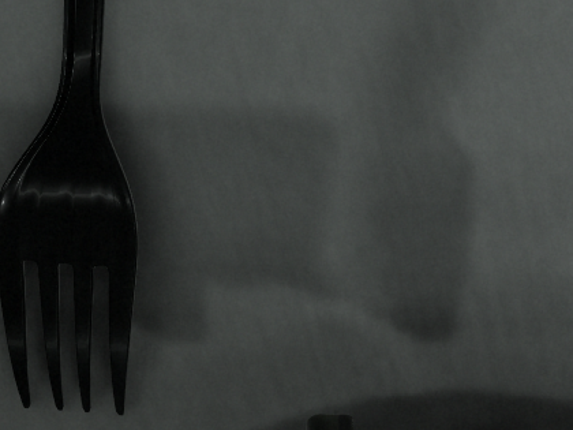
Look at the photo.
[request] Estimate the distance that separates the surface at 77,144 and the black fork @ 81,223. Answer in metres.
[reply] 0.015 m.
[request] From the surface at 89,174, how far is the surface at 14,266, in metres?
[reply] 0.024 m.
[request] At what distance from the camera does the black fork @ 81,223 appear, in metres?
[reply] 0.194 m.
